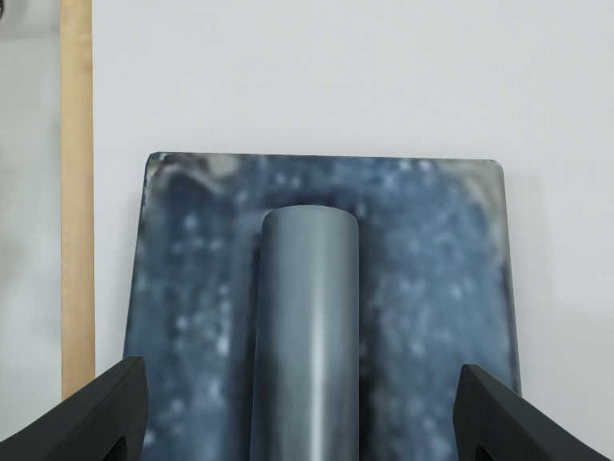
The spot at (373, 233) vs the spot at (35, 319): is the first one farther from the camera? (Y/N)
N.
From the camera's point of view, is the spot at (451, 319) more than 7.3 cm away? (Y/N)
Y.
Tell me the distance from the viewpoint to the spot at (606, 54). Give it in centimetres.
Depth: 22.2 cm.
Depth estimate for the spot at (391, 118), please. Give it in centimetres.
21.3 cm from the camera.
